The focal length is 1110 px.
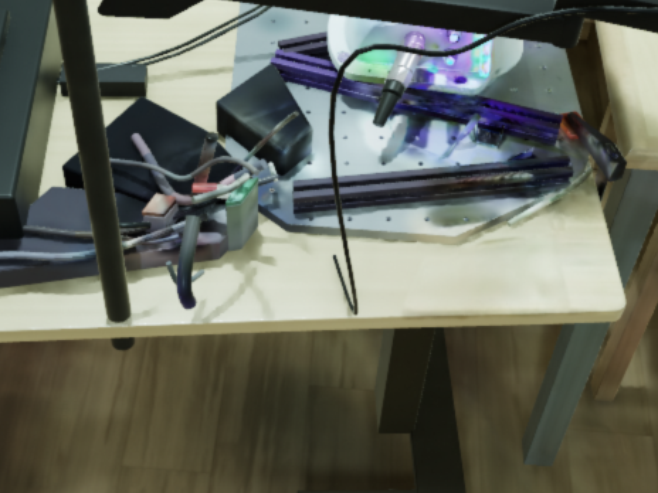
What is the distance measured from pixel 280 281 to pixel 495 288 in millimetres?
214

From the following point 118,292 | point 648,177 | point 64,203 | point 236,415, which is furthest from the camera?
point 236,415

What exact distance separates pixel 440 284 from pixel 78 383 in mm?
1049

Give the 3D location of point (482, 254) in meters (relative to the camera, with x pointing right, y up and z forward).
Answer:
(0.157, -0.008, 1.134)

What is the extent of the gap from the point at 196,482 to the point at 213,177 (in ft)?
2.842

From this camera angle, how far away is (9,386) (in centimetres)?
195.8

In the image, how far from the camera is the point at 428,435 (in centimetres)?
183.3

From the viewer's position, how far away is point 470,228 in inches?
44.82

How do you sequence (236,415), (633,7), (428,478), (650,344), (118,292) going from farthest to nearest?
(650,344)
(236,415)
(428,478)
(118,292)
(633,7)

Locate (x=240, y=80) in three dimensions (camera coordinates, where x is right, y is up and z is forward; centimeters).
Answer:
(-10.2, 19.2, 126.9)

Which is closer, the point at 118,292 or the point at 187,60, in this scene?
the point at 118,292

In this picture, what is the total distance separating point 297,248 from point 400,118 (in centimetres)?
21.6

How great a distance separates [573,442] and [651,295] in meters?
0.331

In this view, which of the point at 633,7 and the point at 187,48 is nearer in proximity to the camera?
the point at 633,7

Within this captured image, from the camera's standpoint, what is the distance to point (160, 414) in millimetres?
1938

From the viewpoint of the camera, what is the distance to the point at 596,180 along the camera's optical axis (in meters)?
1.214

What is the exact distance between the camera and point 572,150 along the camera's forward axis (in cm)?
122.0

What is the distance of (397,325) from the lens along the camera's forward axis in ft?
3.570

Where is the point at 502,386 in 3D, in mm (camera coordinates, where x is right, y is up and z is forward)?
(314, -252, 2014)

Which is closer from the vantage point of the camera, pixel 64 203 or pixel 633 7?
pixel 633 7

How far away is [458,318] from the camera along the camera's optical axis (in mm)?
1086

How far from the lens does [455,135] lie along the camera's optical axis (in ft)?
4.025

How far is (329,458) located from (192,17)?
860 mm
